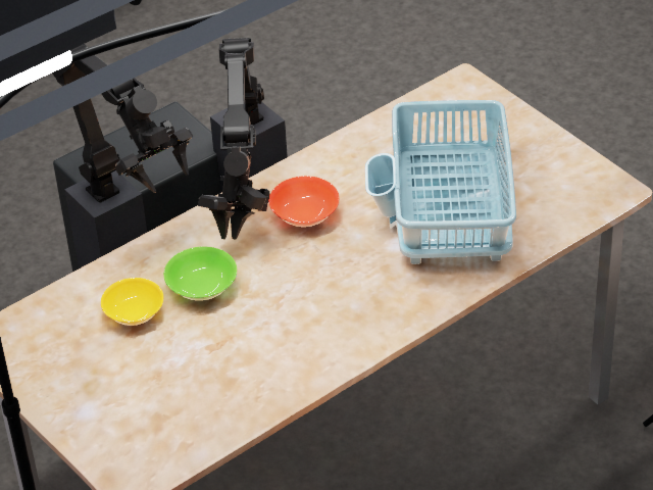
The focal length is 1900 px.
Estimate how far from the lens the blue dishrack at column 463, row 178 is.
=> 4.68 m
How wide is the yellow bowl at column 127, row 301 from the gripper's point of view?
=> 0.13 m
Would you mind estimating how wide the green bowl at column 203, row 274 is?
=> 0.17 m
